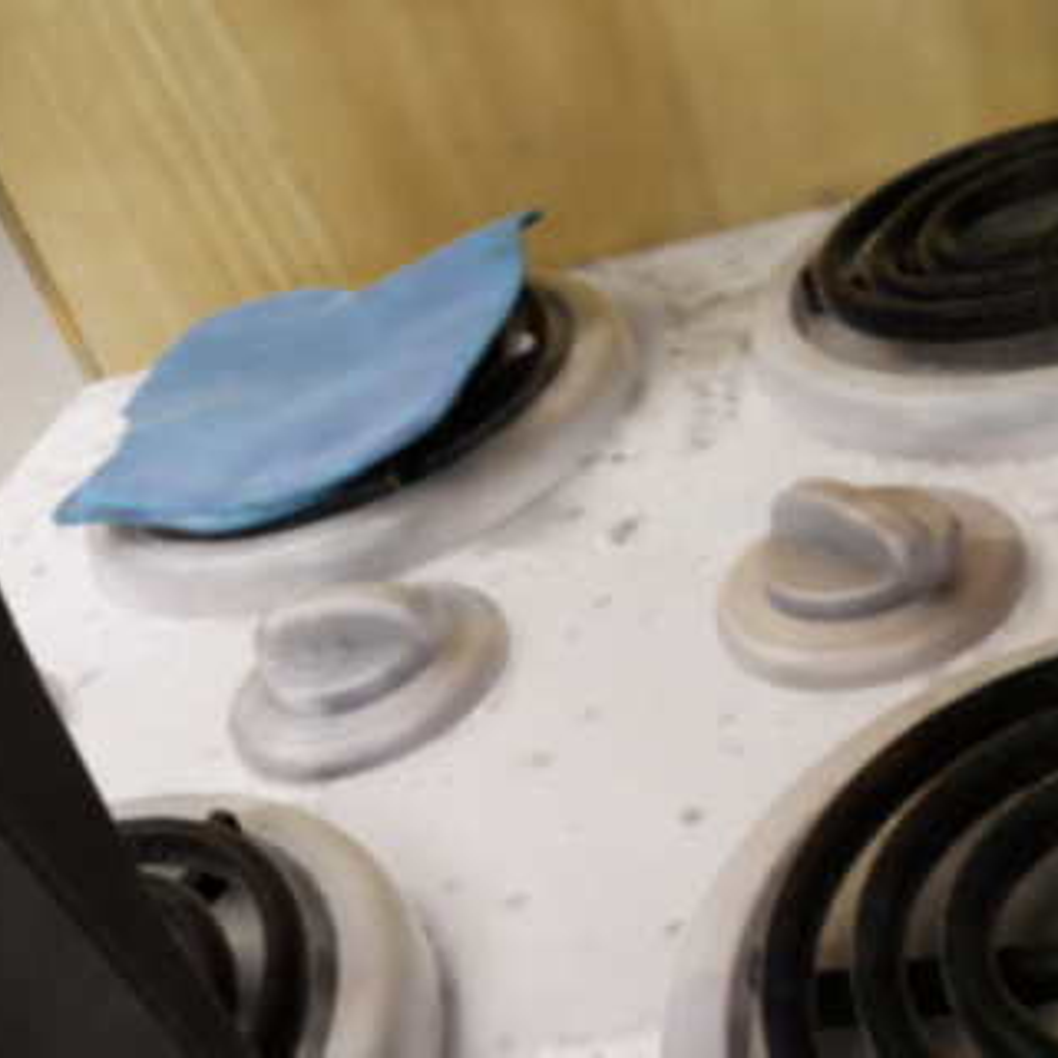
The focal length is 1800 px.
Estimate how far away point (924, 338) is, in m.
0.353
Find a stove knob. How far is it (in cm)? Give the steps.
Position in the image: (332, 666)
Edge pixels: (261, 668), (446, 622)
Size in the image = sqrt((446 - 261)**2 + (668 - 622)**2) = 191 px
Physical size ~ 3.5 cm
Depth = focal length * physical size / size in the image = 1800 * 3.5 / 191 = 33.0 cm
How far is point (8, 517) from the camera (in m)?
0.454
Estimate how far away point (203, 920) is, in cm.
25.6
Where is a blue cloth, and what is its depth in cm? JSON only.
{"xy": [243, 438], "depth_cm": 38.5}
